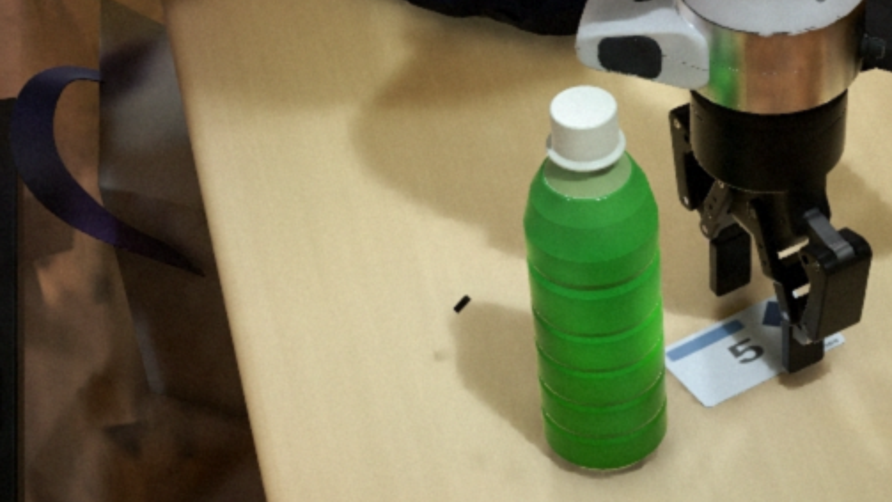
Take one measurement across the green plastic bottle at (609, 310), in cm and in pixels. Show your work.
Real size ≈ 6.2 cm
Edges: (532, 316), (663, 307)
Size in the image = √((663 - 532)² + (316 - 307)²) = 131 px
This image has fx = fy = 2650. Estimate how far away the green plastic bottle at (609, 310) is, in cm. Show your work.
Depth = focal length × real size / size in the image = 2650 × 6.2 / 131 = 125.4 cm
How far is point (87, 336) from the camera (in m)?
2.037
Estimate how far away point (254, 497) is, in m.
1.905
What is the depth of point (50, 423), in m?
1.971
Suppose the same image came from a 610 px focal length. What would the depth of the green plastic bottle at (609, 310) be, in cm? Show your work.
Depth = focal length × real size / size in the image = 610 × 6.2 / 131 = 28.9 cm
